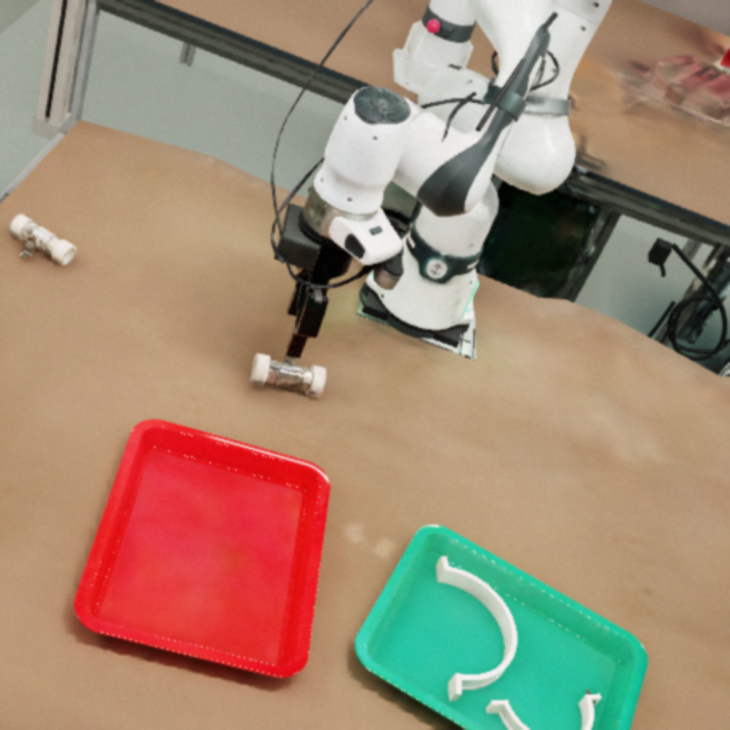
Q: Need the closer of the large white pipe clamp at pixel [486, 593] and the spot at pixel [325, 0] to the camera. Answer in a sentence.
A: For the large white pipe clamp at pixel [486, 593] versus the spot at pixel [325, 0], closer to the camera is the large white pipe clamp at pixel [486, 593].
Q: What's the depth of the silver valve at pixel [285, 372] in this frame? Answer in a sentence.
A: The silver valve at pixel [285, 372] appears at a camera distance of 1.58 m.
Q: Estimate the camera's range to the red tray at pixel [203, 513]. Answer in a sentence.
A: Along the camera's viewing axis, the red tray at pixel [203, 513] is 1.39 m out.
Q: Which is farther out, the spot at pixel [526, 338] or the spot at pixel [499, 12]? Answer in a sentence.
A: Between the spot at pixel [526, 338] and the spot at pixel [499, 12], the greater distance from the camera belongs to the spot at pixel [526, 338].
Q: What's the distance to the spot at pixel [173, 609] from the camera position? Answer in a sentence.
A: The image puts the spot at pixel [173, 609] at a depth of 1.27 m.
